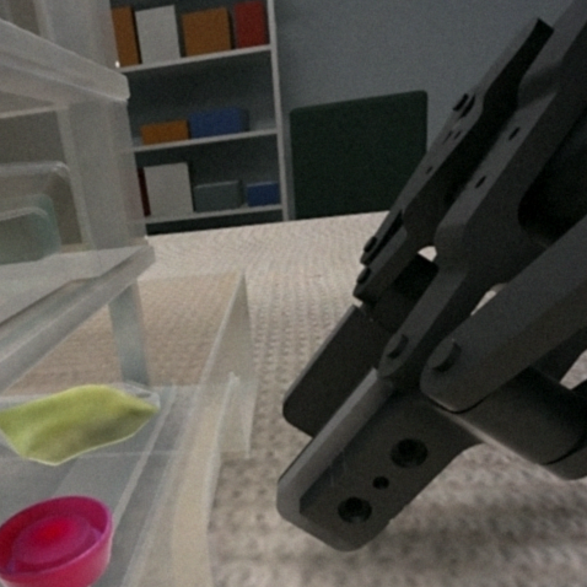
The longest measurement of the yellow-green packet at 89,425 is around 2.3 inches.
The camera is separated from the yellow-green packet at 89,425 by 7.1 inches.
